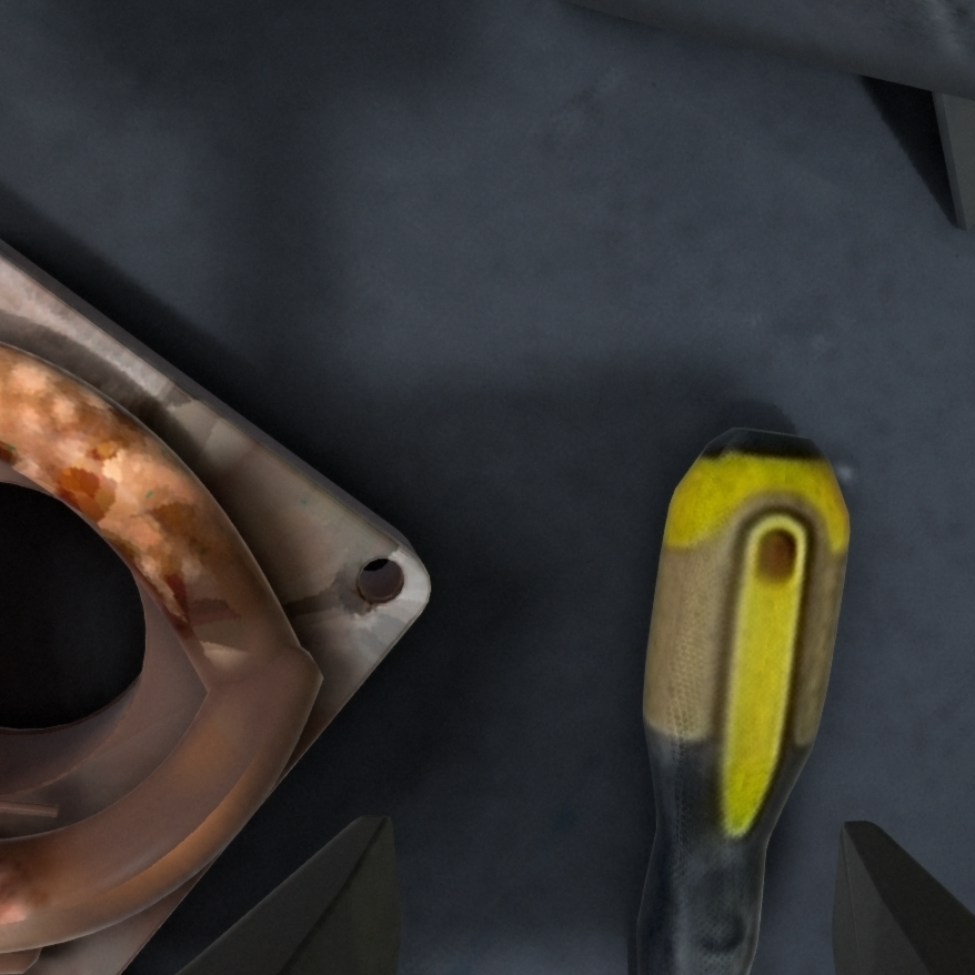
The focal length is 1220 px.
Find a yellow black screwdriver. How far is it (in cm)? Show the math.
Position in the image: (737, 693)
Opposite edges: (643, 708), (817, 733)
Size in the image = √((817 - 643)² + (733 - 708)²) = 176 px
Physical size ≈ 2.6 cm
Depth = focal length × physical size / size in the image = 1220 × 2.6 / 176 = 18.0 cm
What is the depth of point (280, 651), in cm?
14.3
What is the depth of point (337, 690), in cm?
15.4
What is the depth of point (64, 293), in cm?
15.5
